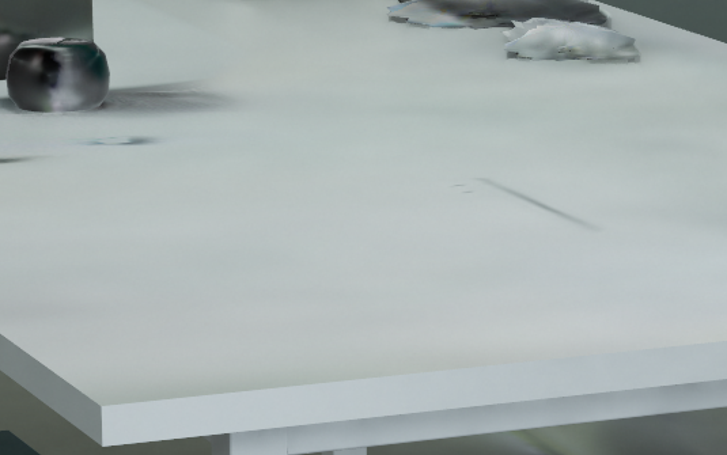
(1) At what distance from the camera does the spot at pixel (x=526, y=6) appear? A rough figure will do.
Solution: 5.2 metres
(2) How far is the spot at pixel (x=553, y=27) from the spot at pixel (x=526, y=6)? A rough figure will do.
Solution: 0.2 metres
(3) Guess how far the spot at pixel (x=40, y=57) is from the lens. A rough figure will do.
Solution: 4.6 metres
(4) Determine the distance from the spot at pixel (x=40, y=57) to the spot at pixel (x=616, y=52). A rough figure will do.
Solution: 0.7 metres
